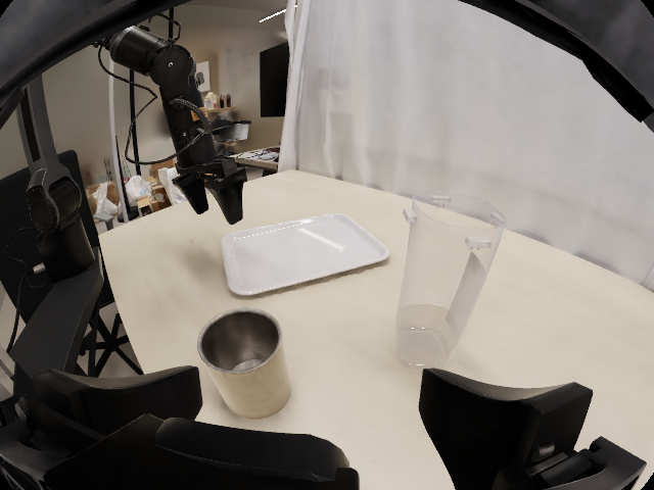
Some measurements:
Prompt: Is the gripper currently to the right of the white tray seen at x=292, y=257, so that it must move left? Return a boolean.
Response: True

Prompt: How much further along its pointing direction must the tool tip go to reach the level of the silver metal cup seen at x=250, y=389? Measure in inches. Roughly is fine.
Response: About 3in.

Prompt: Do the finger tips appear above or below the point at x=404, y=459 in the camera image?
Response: Above.

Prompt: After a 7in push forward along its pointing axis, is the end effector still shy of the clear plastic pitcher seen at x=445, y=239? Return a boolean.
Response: False

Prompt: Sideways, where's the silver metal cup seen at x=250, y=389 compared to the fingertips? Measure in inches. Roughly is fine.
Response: 2in left.

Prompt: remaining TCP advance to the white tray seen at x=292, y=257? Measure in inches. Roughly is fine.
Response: About 13in.

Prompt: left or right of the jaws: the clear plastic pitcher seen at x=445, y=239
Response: Right.

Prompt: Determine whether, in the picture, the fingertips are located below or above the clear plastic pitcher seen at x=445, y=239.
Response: Below.

